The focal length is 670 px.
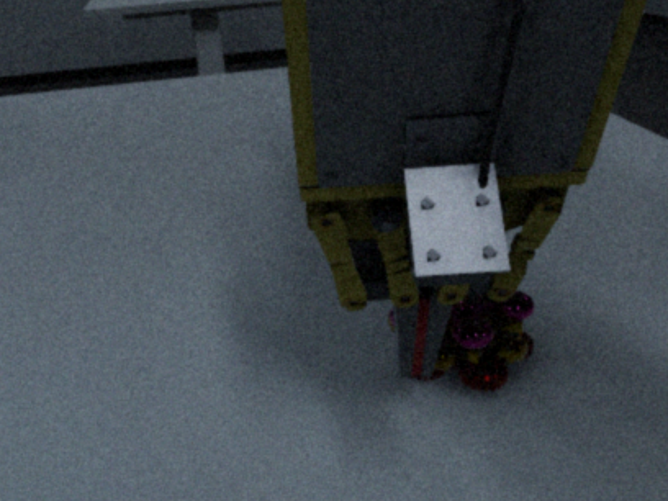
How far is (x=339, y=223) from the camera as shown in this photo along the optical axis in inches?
8.95

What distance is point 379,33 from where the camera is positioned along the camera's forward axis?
173mm

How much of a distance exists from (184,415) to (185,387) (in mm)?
23

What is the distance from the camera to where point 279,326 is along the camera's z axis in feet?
1.327

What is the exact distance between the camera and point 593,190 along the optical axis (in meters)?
0.562

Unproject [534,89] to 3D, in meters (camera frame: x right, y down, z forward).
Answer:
(0.055, -0.044, 0.189)

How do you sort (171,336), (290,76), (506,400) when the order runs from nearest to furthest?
(290,76)
(506,400)
(171,336)

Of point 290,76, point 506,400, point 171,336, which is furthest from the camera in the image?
point 171,336

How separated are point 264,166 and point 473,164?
47.0 cm

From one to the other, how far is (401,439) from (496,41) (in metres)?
0.198

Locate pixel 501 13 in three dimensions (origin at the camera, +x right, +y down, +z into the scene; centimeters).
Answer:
(4.2, -5.9, 17.2)

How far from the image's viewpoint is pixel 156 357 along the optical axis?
0.382 metres

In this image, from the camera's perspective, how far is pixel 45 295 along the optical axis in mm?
452

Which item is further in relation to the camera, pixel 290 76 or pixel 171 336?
pixel 171 336

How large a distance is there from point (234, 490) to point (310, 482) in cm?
3.3

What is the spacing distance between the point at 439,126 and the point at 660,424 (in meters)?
0.208

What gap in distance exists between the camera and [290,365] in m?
0.369

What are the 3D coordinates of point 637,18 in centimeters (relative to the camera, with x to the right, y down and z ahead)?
(7.7, -5.9, 17.5)

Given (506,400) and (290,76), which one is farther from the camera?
(506,400)

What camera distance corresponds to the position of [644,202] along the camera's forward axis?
0.536 metres

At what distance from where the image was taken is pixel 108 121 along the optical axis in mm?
830

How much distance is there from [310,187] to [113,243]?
35.0 cm
